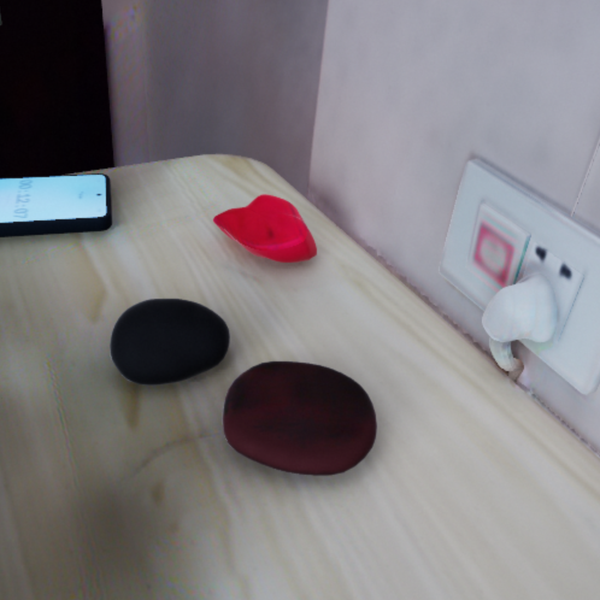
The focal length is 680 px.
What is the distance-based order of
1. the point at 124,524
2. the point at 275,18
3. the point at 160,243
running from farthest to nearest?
the point at 275,18, the point at 160,243, the point at 124,524

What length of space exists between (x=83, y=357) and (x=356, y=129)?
0.247 meters

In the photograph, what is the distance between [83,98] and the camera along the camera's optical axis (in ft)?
4.844

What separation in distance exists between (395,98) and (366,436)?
22.9cm

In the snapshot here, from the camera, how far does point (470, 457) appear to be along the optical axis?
0.334m

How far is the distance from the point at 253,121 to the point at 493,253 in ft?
2.059

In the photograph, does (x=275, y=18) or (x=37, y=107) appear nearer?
(x=275, y=18)

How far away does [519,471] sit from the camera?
329mm

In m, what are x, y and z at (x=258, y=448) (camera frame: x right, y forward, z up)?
(-0.019, 0.304, -0.067)

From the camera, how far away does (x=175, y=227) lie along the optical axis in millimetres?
493

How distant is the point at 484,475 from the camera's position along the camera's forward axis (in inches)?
12.82

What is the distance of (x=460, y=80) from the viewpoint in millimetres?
381

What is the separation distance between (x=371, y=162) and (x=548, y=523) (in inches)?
10.42

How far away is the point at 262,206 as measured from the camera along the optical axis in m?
0.453

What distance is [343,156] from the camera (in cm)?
50.5

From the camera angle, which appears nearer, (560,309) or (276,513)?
(276,513)

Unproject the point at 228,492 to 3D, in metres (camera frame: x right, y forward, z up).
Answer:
(-0.033, 0.306, -0.087)
